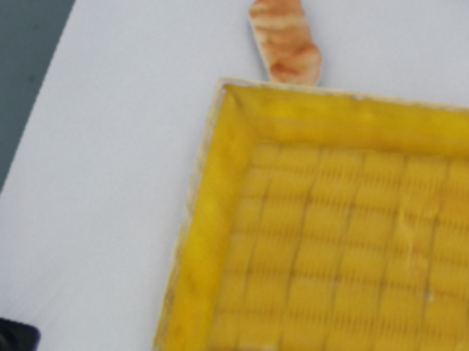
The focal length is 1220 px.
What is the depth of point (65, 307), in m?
1.212
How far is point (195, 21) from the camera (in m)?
1.313
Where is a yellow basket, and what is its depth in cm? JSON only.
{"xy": [340, 240], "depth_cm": 121.5}
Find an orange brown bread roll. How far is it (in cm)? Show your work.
Location: (285, 36)
Edge pixels: (259, 51), (311, 32)
Size in pixels = sqrt((311 - 259)**2 + (51 - 32)**2) = 55 px
Real size ~ 5.7 cm
Distance from the camera = focal length * real size / size in pixels = 1220 * 5.7 / 55 = 126.4 cm
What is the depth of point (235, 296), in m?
1.199
